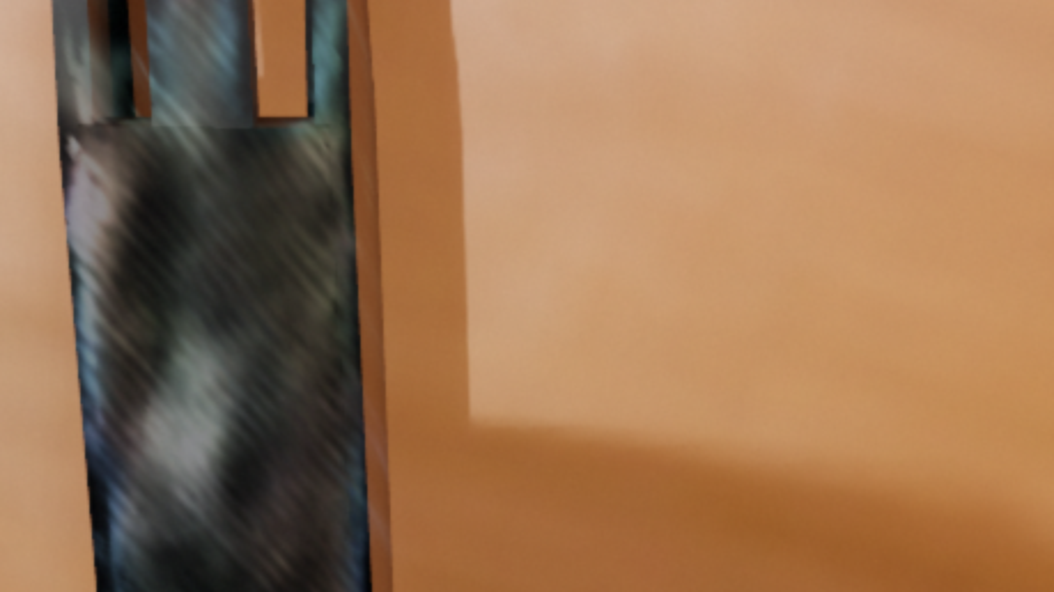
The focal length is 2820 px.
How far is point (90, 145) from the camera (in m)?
0.124
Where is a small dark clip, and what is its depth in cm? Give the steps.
Position in the image: (198, 253)
Endpoints: (68, 253), (380, 237)
Size in pixels = √((380 − 68)² + (253 − 237)²) = 312 px
Physical size ≈ 1.4 cm
Distance from the camera = focal length × physical size ÷ size in pixels = 2820 × 1.4 ÷ 312 = 12.7 cm
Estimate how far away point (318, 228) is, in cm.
12.5
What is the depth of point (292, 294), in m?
0.126
